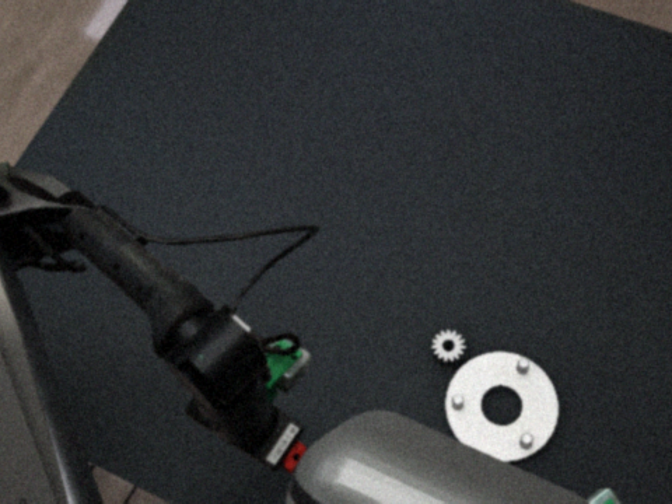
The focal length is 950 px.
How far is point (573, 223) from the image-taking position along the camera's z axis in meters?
1.269

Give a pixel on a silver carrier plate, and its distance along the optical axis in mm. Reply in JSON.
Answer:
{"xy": [541, 419], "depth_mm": 1162}

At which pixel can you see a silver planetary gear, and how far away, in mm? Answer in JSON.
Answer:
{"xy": [437, 353], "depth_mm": 1190}

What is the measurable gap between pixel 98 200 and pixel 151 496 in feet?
3.106

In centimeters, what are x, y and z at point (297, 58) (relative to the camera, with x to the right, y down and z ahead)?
(-5.7, -28.8, 141.7)

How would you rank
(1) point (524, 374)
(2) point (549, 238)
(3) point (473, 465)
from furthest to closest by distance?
(2) point (549, 238), (1) point (524, 374), (3) point (473, 465)

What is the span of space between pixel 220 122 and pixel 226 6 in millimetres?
207

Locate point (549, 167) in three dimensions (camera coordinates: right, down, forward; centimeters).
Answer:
(29.3, -11.6, 130.5)

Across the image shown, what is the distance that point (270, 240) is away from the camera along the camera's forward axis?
130.3cm

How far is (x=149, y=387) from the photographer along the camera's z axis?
4.057ft

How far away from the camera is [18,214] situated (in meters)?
0.822

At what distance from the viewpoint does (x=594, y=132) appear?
4.330ft

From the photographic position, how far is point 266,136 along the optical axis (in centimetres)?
136.9

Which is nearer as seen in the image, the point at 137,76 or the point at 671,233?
the point at 671,233

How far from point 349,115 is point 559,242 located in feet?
1.148

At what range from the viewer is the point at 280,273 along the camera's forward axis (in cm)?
128.2

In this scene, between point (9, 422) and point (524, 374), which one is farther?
point (524, 374)

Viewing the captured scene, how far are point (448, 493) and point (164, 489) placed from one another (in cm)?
74.9

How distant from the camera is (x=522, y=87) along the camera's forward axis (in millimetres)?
1359
